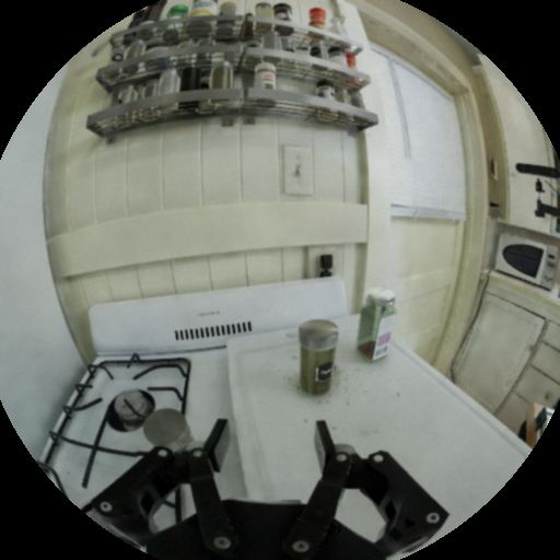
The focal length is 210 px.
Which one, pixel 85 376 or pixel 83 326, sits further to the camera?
pixel 83 326

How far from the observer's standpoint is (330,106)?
0.32m

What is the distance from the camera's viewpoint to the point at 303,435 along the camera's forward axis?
0.18 meters

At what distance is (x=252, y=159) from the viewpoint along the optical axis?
0.39 metres

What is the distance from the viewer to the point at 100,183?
29.8cm

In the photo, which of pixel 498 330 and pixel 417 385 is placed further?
pixel 498 330

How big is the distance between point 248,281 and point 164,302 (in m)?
0.19

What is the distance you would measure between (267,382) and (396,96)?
1.02m

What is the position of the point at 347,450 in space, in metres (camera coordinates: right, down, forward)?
(0.038, 0.097, 0.088)

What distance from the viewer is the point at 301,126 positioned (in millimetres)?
393

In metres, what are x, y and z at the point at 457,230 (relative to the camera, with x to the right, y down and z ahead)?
(0.991, -0.277, 0.851)

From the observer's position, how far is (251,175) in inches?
15.79

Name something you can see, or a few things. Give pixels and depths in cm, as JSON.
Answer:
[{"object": "microwave", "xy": [511, 264], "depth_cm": 72.4}, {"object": "square jar", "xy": [374, 316], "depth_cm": 25.5}, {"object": "burner grate", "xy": [96, 366], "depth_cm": 26.5}, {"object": "cupboard door", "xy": [492, 363], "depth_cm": 77.0}, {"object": "thyme jar", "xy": [322, 361], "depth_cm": 20.8}]

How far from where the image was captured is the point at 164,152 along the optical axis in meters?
0.33

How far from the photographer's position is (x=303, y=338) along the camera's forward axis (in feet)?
0.69

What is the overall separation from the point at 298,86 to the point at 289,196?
29.6 cm

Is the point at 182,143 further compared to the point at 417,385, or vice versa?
the point at 182,143

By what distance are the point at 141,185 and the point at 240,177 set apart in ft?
0.69
